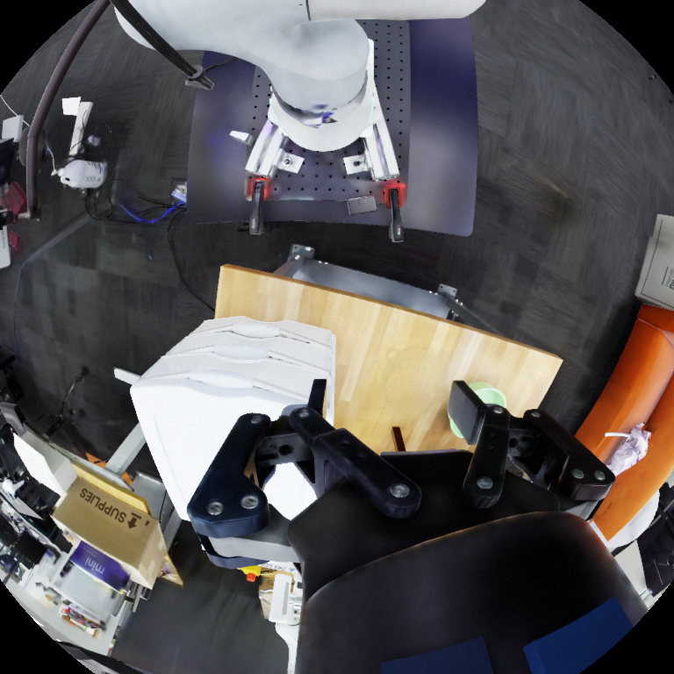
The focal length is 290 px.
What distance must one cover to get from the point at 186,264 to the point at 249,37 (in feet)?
4.343

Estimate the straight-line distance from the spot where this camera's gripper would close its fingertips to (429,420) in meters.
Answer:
0.593

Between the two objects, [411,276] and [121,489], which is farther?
[411,276]

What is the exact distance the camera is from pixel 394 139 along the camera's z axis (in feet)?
1.446

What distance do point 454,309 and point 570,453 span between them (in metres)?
1.156

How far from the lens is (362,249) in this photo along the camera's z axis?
122.0cm

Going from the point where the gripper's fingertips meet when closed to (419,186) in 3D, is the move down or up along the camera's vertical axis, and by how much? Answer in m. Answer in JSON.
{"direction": "up", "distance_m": 0.322}

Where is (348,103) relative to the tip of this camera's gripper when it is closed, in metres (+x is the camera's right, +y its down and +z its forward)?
(-0.017, -0.304, 0.088)

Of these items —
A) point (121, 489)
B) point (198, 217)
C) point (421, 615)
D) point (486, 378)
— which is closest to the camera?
point (421, 615)

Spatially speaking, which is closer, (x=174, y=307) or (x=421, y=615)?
(x=421, y=615)

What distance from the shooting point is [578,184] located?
3.367ft

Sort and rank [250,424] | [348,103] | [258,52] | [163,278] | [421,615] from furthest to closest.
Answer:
[163,278] → [348,103] → [258,52] → [250,424] → [421,615]

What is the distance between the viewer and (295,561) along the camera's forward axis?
63 millimetres

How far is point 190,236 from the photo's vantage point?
118.4cm

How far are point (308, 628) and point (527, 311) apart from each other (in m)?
1.666

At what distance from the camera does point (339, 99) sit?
239 millimetres

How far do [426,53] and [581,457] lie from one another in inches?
27.72

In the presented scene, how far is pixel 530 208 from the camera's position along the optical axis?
1.110 metres

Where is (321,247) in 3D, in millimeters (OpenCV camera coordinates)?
(-68, -396, 1216)

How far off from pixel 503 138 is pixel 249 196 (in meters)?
1.294

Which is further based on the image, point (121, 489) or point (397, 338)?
point (121, 489)

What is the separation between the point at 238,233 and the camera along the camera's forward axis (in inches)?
46.77

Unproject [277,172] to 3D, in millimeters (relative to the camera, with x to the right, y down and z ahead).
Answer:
(-110, -307, 465)

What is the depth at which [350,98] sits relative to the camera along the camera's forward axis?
0.250m

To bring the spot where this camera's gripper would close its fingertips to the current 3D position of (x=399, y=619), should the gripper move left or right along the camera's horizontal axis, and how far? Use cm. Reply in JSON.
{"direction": "left", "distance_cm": 2.2}

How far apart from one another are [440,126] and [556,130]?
129.3 cm

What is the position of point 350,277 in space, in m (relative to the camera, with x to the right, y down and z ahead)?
(0.059, -0.255, 1.212)
